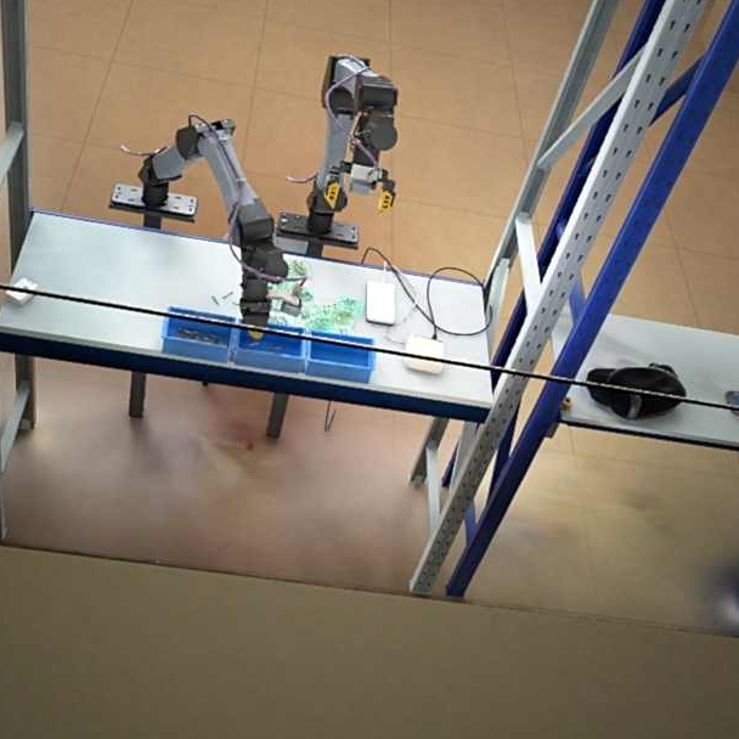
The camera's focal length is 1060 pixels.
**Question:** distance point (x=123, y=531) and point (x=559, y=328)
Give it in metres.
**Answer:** approx. 1.30 metres

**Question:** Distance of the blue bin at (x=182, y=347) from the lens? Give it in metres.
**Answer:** approx. 2.28 metres

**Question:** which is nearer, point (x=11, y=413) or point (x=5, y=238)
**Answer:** point (x=11, y=413)

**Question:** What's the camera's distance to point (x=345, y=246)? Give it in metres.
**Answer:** approx. 2.68 metres

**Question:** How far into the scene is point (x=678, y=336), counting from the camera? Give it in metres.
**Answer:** approx. 2.72 metres

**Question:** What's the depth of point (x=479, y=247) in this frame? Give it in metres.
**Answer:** approx. 4.11 metres

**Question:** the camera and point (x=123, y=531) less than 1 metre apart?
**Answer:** no

